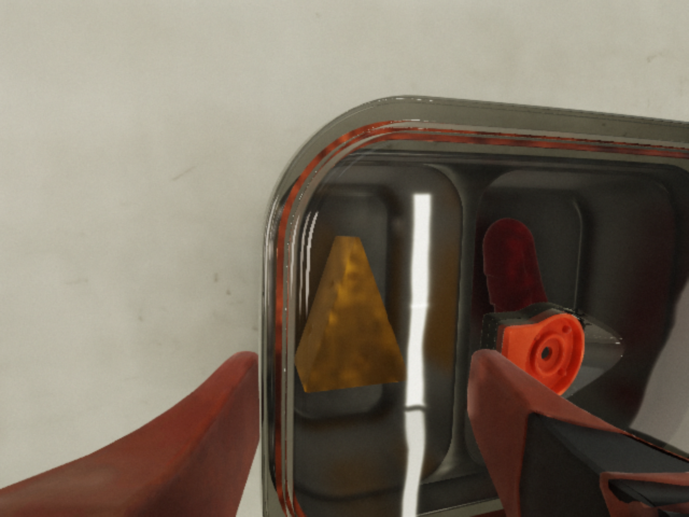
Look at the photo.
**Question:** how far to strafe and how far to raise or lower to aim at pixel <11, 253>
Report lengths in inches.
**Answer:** About 5.7 in left and 0.8 in up.

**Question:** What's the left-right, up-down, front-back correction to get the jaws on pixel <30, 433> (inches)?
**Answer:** Travel 5.7 in left, 2.3 in down and 1.7 in forward.

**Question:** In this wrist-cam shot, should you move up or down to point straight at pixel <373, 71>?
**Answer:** Up, in its own frame.

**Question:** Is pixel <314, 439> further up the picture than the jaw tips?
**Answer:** No.

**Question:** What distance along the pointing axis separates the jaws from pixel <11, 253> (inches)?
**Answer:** About 2.3 in.

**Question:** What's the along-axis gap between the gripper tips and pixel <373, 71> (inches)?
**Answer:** It's 4.8 in.

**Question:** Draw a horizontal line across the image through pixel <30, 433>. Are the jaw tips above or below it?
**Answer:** The jaw tips appear above pixel <30, 433> in the image.

